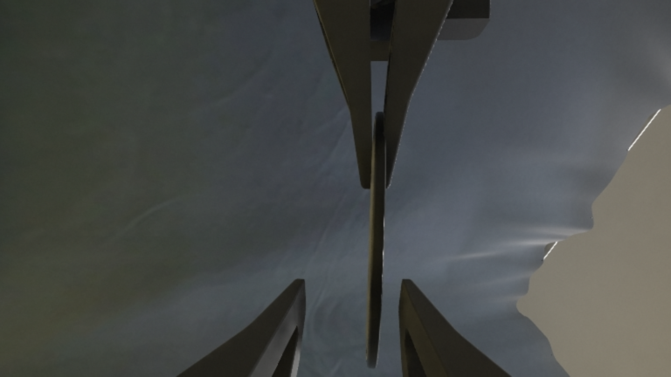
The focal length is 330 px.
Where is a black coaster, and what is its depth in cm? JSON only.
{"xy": [377, 147], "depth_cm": 11.5}
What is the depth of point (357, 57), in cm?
10.8
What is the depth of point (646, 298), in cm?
145.4
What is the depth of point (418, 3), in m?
0.103
